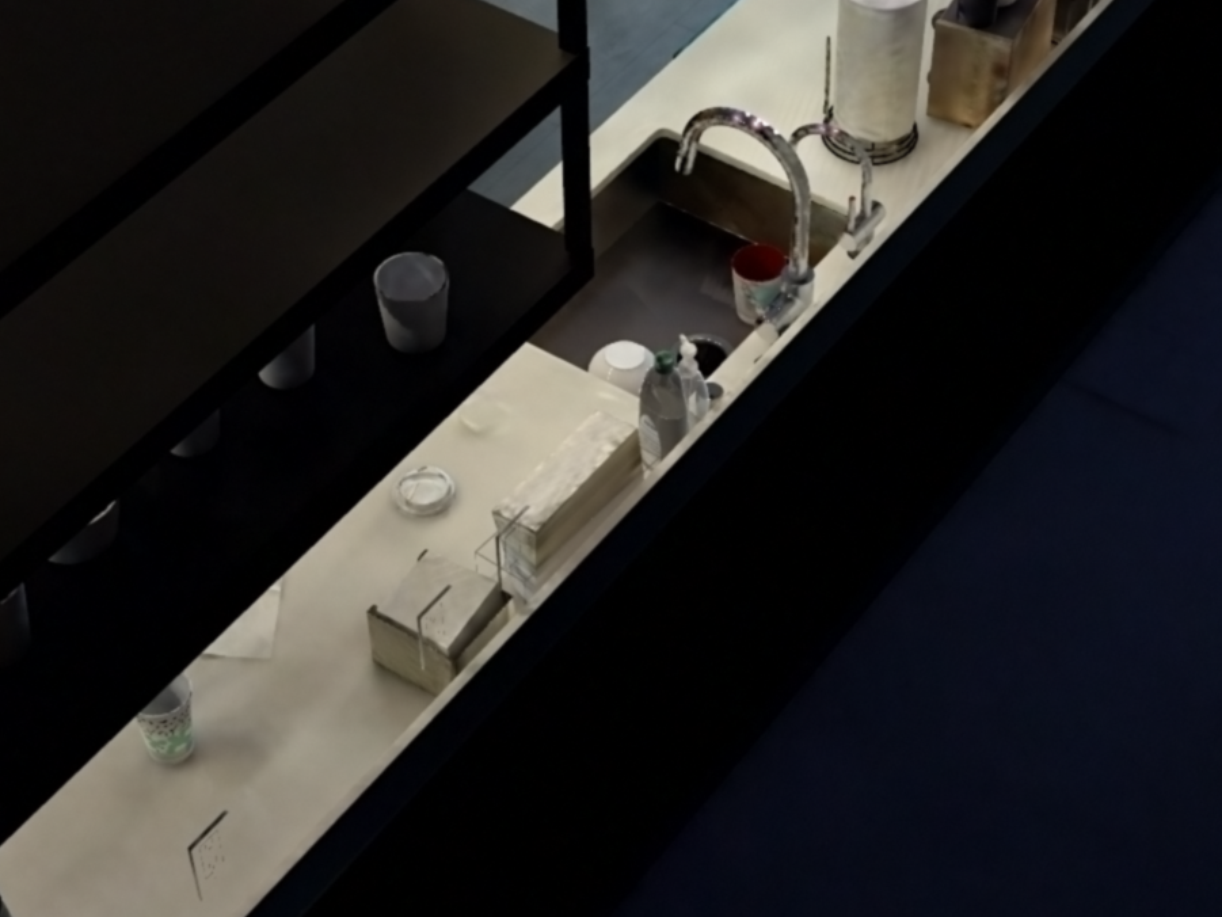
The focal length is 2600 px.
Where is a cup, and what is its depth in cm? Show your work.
Location: (419, 314)
Edge pixels: (411, 252), (411, 354)
Size in the image = 354 - 252 = 102 px
True size ≈ 12.3 cm
Depth = focal length · true size / size in the image = 2600 · 12.3 / 102 = 313.5 cm
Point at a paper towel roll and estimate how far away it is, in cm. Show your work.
Location: (874, 54)
Edge pixels: (836, 47), (922, 51)
Size in the image = √((922 - 836)² + (51 - 47)²) = 86 px
True size ≈ 13.9 cm
Depth = focal length · true size / size in the image = 2600 · 13.9 / 86 = 420.2 cm
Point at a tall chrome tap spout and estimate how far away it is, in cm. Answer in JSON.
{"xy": [781, 145], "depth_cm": 387.2}
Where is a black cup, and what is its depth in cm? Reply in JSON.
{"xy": [973, 3], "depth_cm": 427.4}
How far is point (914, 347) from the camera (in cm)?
443.6
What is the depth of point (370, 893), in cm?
355.6
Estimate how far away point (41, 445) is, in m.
2.632
